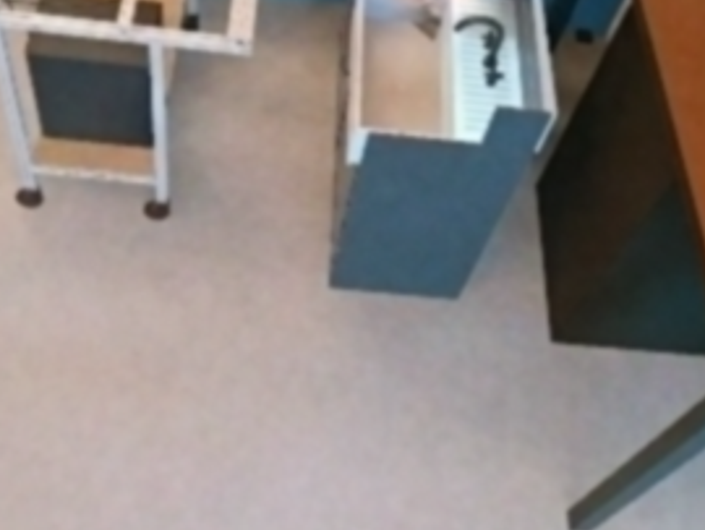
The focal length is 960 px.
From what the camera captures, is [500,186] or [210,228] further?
[210,228]

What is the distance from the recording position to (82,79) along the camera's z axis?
1718 millimetres

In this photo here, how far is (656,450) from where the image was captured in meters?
1.489

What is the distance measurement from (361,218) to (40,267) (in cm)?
67.2

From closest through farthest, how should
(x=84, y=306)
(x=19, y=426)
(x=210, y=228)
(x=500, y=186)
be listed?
(x=500, y=186) < (x=19, y=426) < (x=84, y=306) < (x=210, y=228)

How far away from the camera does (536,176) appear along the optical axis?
87.66 inches

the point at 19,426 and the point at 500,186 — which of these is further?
the point at 19,426

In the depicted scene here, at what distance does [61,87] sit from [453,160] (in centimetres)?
72.9

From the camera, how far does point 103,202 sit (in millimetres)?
2030

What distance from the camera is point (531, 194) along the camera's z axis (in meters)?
2.199

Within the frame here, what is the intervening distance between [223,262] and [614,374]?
0.838 meters

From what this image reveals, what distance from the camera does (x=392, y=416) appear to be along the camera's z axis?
6.227 ft

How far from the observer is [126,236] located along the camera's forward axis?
2.000 m

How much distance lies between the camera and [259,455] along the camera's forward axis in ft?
5.985

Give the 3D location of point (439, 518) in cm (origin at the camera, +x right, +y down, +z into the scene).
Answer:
(16.0, 46.1, 181.8)

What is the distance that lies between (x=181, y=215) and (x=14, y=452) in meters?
0.576

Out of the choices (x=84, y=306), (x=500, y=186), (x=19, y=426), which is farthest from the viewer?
(x=84, y=306)

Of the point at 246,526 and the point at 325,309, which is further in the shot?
the point at 325,309

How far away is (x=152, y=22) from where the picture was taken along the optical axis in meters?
1.728

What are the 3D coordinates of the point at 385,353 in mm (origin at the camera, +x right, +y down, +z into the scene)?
(65, 176, 1958)

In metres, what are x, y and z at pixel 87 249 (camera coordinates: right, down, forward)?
(-0.541, -0.033, 1.973)

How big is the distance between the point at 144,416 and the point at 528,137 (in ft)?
2.876

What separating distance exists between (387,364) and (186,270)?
1.481ft
